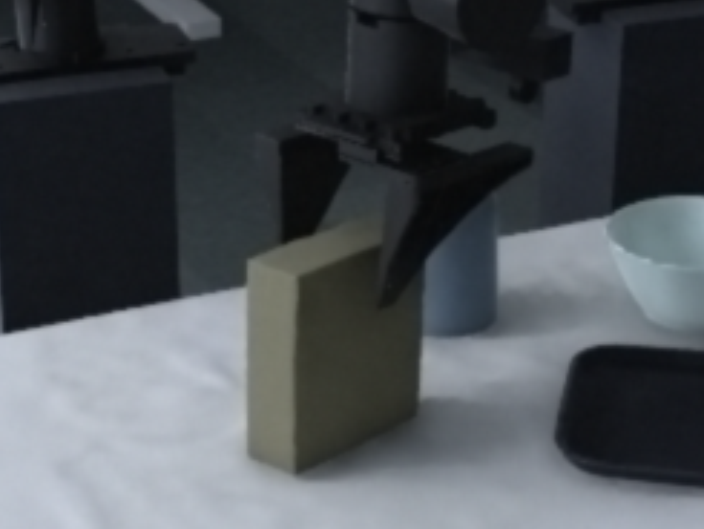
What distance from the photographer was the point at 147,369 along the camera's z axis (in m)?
1.39

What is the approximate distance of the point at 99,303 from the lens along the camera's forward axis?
1687mm

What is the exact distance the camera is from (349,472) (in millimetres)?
1271

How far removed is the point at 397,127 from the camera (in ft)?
3.99

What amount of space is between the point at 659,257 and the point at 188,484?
0.40 meters

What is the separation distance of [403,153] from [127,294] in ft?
1.73

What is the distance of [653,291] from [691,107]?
0.41 m

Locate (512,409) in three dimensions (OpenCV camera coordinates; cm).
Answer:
(9.6, 8.7, 134.0)

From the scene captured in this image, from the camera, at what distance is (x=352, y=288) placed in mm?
1253

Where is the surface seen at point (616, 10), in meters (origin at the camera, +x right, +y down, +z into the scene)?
(0.207, -0.199, 1.774)

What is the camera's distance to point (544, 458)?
128.7 centimetres

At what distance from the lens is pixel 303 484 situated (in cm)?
125.8

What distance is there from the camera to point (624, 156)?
1.79 meters

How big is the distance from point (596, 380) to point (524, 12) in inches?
11.38

